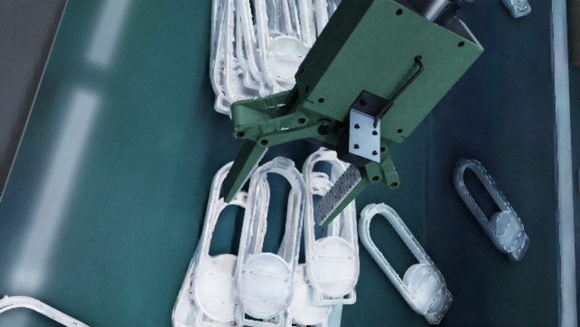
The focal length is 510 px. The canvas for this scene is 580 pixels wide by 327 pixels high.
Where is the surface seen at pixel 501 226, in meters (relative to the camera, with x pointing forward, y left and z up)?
(0.751, -0.314, -0.093)

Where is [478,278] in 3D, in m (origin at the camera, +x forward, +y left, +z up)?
(0.711, -0.264, -0.161)

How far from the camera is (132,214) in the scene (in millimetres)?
491

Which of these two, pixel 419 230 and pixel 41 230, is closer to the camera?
pixel 41 230

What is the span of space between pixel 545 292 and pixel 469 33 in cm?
57.4

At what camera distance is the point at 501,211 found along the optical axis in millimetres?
768

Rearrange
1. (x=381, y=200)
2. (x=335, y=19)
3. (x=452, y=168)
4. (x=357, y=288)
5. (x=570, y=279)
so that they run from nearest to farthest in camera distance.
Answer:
1. (x=335, y=19)
2. (x=357, y=288)
3. (x=381, y=200)
4. (x=452, y=168)
5. (x=570, y=279)

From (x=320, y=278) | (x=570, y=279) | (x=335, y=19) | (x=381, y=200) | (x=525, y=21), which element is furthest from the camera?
(x=525, y=21)

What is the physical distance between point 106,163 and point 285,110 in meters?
0.201

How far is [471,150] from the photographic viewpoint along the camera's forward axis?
0.766 metres

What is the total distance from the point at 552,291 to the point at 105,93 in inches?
27.82

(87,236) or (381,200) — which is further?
(381,200)

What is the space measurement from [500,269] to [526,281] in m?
0.056

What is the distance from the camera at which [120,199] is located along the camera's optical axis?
1.604 feet

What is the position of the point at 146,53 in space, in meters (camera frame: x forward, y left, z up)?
(0.536, 0.152, 0.117)

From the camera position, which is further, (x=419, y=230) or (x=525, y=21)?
(x=525, y=21)

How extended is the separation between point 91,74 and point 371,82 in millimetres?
297

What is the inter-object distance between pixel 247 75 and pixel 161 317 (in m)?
0.250

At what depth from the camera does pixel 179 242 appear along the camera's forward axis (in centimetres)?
50.8

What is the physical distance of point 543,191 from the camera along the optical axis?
0.830m

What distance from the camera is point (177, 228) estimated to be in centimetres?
51.0

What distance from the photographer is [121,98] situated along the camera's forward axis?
512 millimetres

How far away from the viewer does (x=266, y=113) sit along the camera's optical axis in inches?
15.68
